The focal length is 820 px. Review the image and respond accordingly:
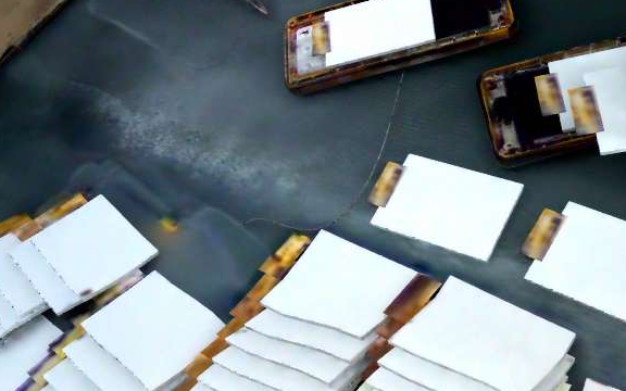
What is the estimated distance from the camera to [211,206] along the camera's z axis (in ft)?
1.363

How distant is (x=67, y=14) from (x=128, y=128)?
0.423 ft

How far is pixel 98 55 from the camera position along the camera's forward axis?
51.4 cm

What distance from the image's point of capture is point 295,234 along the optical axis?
38.5 cm

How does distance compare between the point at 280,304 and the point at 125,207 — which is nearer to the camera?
the point at 280,304

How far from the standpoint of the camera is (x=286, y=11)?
481 mm

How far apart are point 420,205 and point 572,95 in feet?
0.273

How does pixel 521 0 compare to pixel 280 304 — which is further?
pixel 521 0

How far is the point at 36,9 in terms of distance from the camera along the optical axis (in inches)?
21.75

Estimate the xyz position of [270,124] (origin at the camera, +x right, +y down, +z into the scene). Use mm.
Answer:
(-23, -37, 435)

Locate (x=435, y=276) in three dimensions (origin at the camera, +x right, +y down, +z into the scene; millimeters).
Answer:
(53, 35, 353)

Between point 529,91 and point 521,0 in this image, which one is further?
point 521,0

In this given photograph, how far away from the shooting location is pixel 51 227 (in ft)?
1.394

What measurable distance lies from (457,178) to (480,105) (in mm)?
45

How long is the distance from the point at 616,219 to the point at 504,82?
0.090 metres

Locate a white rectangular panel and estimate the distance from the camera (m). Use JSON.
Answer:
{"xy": [472, 198], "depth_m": 0.366}

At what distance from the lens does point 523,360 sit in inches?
11.85

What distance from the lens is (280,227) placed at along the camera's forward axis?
39.4 centimetres
